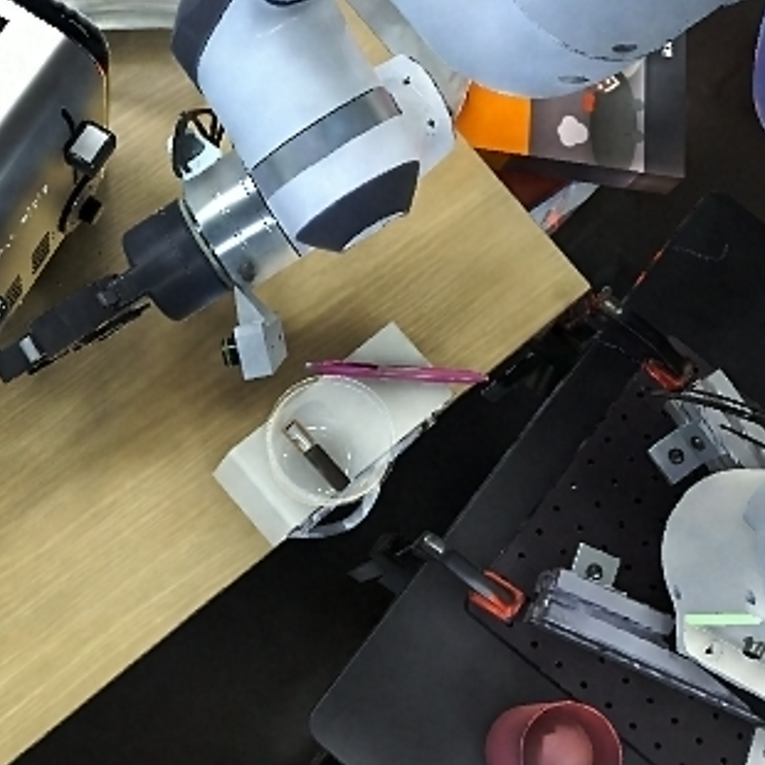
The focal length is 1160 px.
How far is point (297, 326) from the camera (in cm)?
94.8
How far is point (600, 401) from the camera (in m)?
0.984
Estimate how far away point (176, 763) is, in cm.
160.1
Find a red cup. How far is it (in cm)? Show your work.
Pixel: (512, 726)
Endpoints: (486, 756), (621, 756)
Apparent span = 621 − 486 = 135 px
Physical span ≈ 10.1 cm
Distance from the camera = focal length × physical span / apparent span = 1160 × 10.1 / 135 = 86.8 cm
